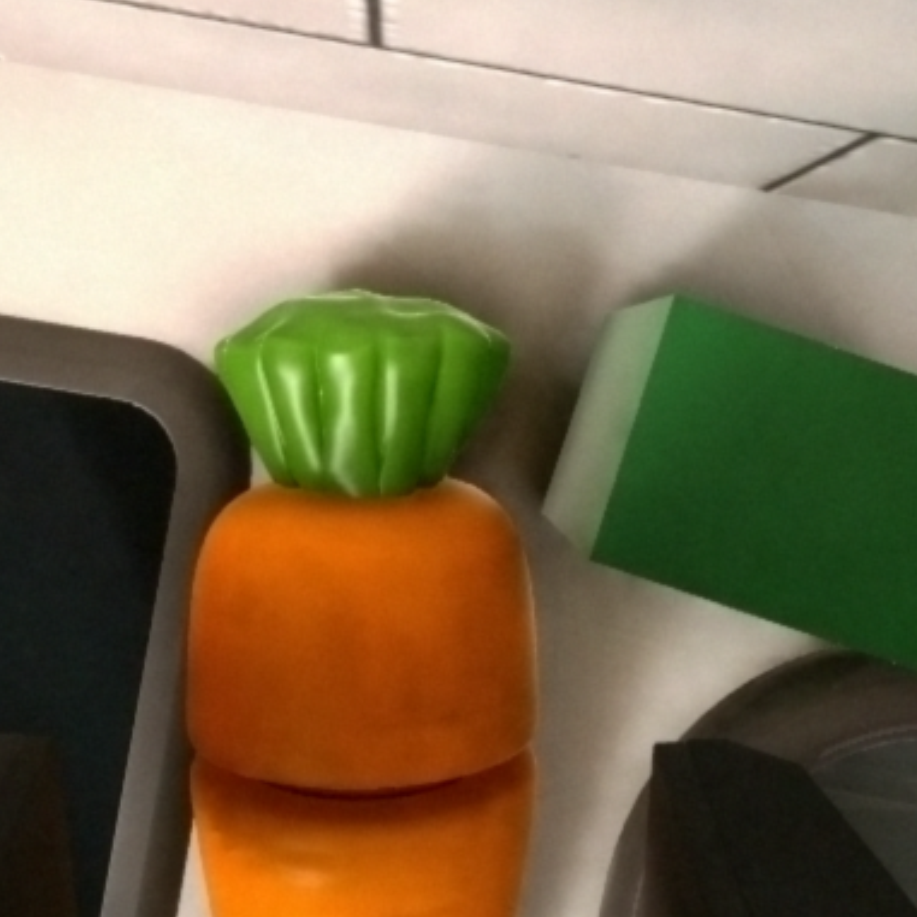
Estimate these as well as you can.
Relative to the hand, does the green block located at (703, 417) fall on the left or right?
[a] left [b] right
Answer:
[b]
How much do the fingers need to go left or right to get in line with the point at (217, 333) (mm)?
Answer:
20mm to the left
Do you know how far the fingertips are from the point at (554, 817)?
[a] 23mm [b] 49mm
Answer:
[b]
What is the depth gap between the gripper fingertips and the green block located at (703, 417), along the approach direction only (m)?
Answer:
0.018m
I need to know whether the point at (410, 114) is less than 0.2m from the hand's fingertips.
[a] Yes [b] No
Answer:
[a]
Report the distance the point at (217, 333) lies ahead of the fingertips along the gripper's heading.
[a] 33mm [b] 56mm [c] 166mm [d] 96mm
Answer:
[b]
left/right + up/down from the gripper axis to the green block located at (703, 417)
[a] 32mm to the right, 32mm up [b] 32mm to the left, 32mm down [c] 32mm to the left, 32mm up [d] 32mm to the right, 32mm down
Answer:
[a]
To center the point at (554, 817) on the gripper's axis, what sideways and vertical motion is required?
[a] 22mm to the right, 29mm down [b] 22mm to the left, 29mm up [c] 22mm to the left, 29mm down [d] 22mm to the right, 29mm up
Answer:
[a]
